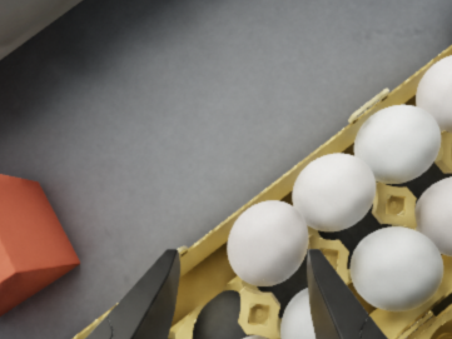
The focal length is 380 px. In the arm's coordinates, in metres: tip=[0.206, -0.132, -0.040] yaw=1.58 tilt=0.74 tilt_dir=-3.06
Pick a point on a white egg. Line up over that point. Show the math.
White egg: pixel (319, 187)
Spot straight below the gripper: (252, 253)
Offset right in the picture ≈ 0.032 m
Offset up in the picture ≈ 0.031 m
Picture right, in the arm's axes = (cos(yaw), sin(yaw)) = (cos(1.58), sin(1.58)) = (-0.009, 1.000)
Picture up, in the arm's axes = (-sin(yaw), cos(yaw)) = (-1.000, -0.009)
Move = offset right × picture right + offset up × picture up = 0.032 × (-0.009, 1.000) + 0.031 × (-1.000, -0.009) = (-0.031, 0.032) m
New position = tip + move = (0.206, -0.132) + (-0.031, 0.032) = (0.175, -0.100) m
Length of the move = √((-0.031)² + 0.032²) = 0.045 m
Already lined up (within 0.02 m)? 0.045 ≥ 0.02, so no
